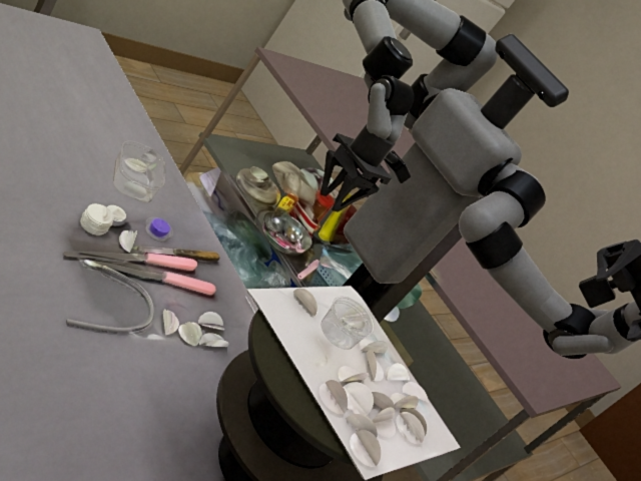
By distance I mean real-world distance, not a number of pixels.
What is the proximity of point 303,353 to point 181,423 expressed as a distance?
27.4 centimetres

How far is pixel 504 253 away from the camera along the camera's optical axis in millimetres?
1348

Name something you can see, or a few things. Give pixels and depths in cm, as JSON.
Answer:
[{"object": "metal bowl", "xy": [306, 238], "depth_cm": 257.4}, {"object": "turntable", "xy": [277, 401], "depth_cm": 97.4}, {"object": "clear box", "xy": [141, 187], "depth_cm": 151.7}]

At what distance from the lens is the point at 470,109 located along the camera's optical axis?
144.2cm

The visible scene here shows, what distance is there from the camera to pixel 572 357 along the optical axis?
1391 mm

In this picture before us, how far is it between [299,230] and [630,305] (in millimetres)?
1452

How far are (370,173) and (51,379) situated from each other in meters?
0.570

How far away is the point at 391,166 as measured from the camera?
1245 millimetres

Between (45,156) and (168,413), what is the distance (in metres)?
0.596

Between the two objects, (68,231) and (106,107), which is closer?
(68,231)

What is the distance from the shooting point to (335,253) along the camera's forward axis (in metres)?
2.474

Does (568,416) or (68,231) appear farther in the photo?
(568,416)

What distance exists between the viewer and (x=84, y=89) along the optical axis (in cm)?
171.6

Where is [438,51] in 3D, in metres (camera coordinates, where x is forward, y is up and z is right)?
(1.490, 0.377, 0.235)

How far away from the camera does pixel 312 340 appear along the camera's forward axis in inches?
43.10

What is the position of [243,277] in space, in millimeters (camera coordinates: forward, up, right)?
(2541, -124, -261)

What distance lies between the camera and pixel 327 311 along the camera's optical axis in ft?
3.835

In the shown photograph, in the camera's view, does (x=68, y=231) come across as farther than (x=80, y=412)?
Yes
